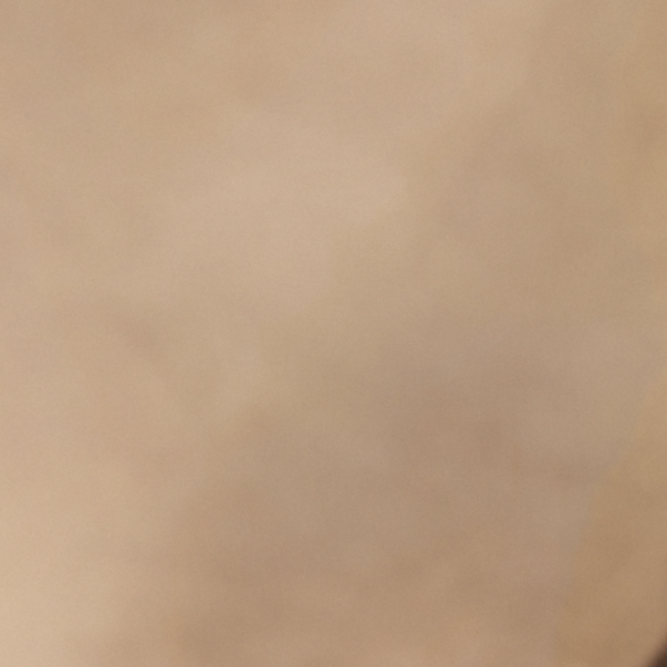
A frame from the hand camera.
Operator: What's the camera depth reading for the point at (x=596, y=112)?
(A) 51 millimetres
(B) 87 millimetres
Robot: B
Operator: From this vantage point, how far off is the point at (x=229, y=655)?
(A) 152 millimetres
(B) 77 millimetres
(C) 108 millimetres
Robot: C
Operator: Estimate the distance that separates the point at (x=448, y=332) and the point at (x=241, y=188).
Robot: 15 millimetres.
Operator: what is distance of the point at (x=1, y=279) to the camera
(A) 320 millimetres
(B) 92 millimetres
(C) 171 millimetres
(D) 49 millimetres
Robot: B
